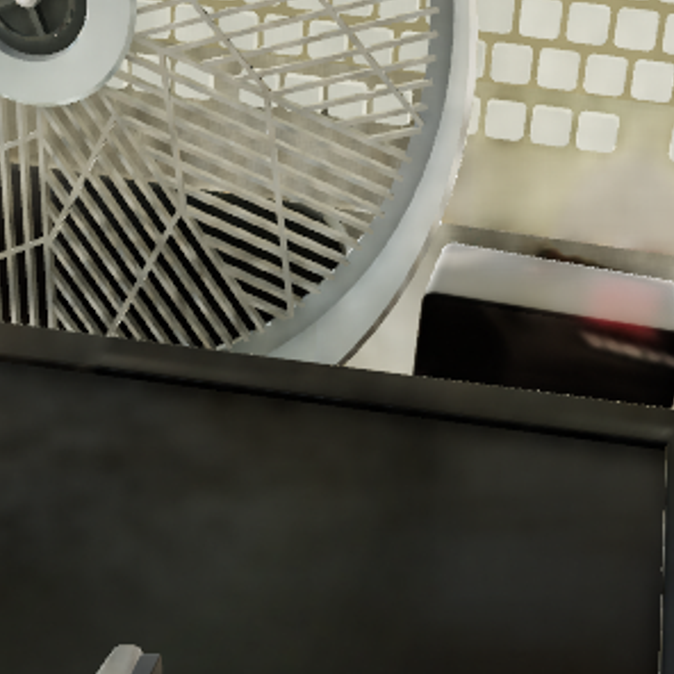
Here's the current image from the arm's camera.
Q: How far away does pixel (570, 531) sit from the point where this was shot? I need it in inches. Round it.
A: The depth is 15 in.
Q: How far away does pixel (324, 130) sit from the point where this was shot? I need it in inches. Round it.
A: The depth is 21 in.
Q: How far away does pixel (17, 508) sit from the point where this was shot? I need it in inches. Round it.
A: The depth is 16 in.
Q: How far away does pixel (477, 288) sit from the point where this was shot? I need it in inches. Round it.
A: The depth is 20 in.
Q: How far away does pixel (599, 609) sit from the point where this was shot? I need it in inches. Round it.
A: The depth is 14 in.
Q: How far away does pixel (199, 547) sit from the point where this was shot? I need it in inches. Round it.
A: The depth is 15 in.
